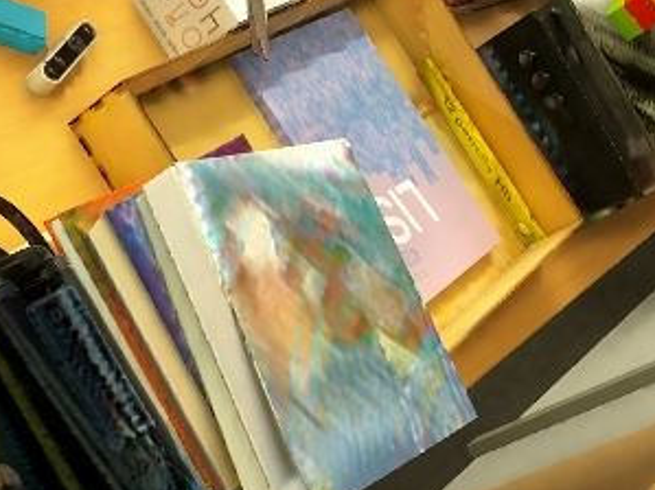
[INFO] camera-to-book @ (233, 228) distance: 87 cm
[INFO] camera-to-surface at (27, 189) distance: 109 cm
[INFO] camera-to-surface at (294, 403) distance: 85 cm
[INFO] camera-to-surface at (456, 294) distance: 141 cm
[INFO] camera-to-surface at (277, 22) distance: 132 cm
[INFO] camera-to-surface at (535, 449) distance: 262 cm
